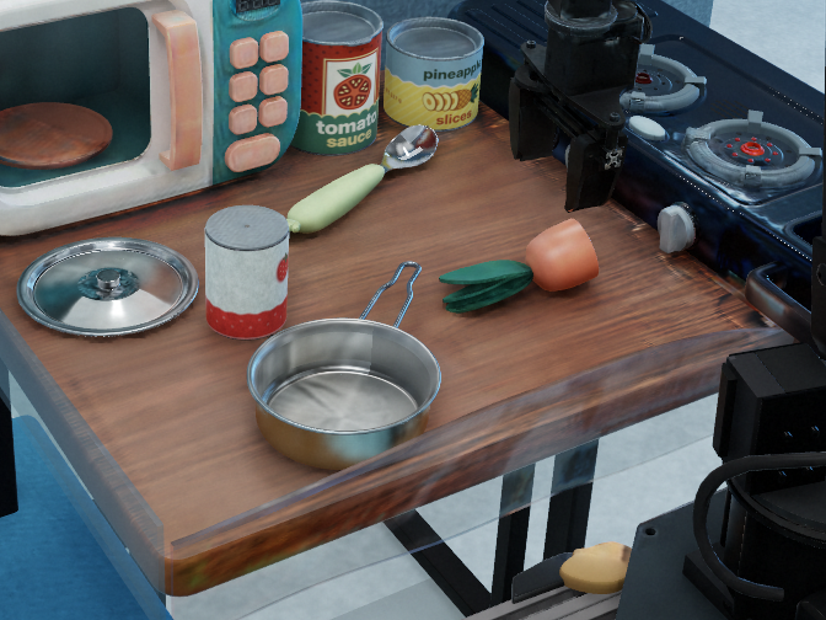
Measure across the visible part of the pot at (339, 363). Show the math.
Real span ≈ 9.7 cm
Edges: (261, 432), (421, 343)
Span in pixels = √((421 - 261)² + (432 - 343)²) = 183 px
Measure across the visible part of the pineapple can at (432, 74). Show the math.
Real span ≈ 6.5 cm
Edges: (384, 72), (480, 76)
Span in pixels = √((480 - 384)² + (76 - 72)²) = 96 px
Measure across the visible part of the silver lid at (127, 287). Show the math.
Real span ≈ 9.9 cm
Edges: (16, 287), (198, 287)
Span in pixels = 198 - 16 = 182 px
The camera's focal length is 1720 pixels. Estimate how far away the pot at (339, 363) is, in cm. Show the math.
Distance = focal length · real span / span in pixels = 1720 · 9.7 / 183 = 91.2 cm
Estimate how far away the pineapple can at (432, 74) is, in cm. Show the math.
Distance = focal length · real span / span in pixels = 1720 · 6.5 / 96 = 116.5 cm
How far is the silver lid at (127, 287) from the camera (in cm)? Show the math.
Distance = focal length · real span / span in pixels = 1720 · 9.9 / 182 = 93.6 cm
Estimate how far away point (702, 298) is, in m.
1.024
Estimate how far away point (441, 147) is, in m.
1.153
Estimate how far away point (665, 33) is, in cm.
124.6
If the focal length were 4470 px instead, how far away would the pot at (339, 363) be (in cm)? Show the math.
Distance = focal length · real span / span in pixels = 4470 · 9.7 / 183 = 236.9 cm
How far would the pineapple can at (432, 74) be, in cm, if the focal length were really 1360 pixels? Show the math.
Distance = focal length · real span / span in pixels = 1360 · 6.5 / 96 = 92.1 cm
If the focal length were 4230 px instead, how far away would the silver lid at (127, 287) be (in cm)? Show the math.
Distance = focal length · real span / span in pixels = 4230 · 9.9 / 182 = 230.1 cm
